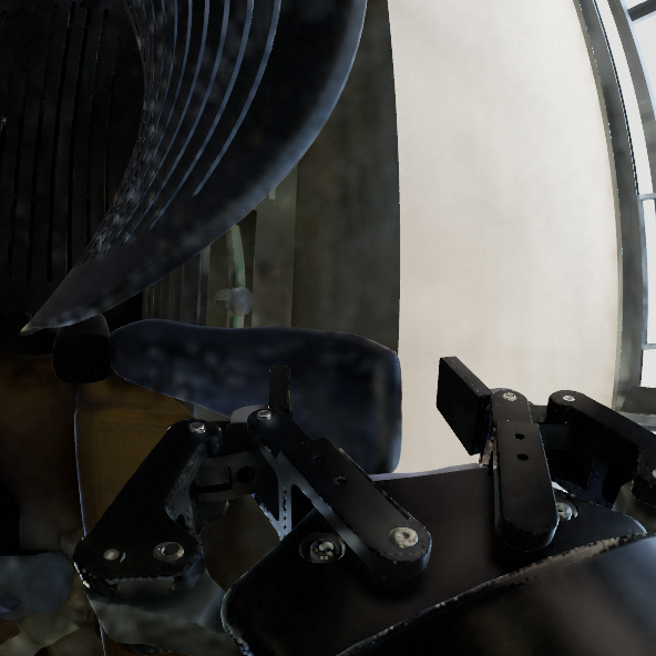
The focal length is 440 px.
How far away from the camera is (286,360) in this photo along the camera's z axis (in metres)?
0.189

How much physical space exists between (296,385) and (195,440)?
84 mm

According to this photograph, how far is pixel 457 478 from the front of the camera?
94mm

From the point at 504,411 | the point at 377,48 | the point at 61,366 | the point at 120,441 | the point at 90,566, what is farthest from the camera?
the point at 377,48

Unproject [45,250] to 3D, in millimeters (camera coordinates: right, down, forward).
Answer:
(-338, -87, 447)

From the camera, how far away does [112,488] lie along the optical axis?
0.319 meters

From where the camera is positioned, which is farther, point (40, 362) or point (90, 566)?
point (40, 362)

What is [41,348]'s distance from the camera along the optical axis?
74.4 cm

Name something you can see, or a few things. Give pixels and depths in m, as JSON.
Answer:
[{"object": "black office chair", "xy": [174, 77], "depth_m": 0.291}]

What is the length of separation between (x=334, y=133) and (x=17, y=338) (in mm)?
819

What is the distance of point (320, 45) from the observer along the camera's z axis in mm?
188

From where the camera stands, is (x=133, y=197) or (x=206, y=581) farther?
(x=133, y=197)

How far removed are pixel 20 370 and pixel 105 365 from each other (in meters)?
0.301

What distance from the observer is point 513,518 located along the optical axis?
71mm

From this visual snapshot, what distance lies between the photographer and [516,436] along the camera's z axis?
99 millimetres

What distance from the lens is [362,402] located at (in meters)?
0.157

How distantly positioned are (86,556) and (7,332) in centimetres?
98.5

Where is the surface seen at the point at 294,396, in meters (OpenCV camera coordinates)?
(-0.014, 0.029, 0.188)
